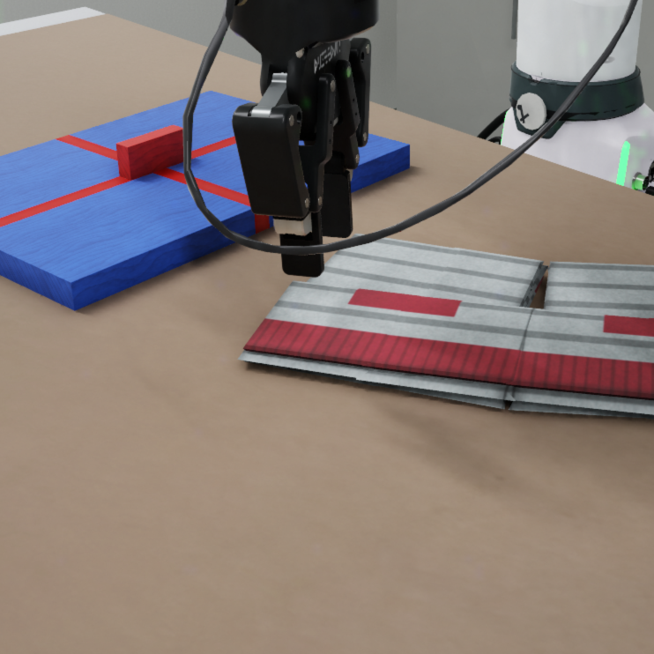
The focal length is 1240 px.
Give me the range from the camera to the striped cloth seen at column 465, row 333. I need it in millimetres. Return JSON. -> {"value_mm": 704}
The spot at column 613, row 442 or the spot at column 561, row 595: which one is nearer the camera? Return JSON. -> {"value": "spot at column 561, row 595"}
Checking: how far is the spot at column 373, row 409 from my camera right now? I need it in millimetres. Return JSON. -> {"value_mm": 663}
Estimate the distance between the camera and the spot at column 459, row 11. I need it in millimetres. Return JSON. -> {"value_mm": 2527}
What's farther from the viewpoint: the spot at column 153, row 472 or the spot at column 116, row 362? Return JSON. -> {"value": "spot at column 116, row 362"}
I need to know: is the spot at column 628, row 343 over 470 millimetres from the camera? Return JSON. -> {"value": true}
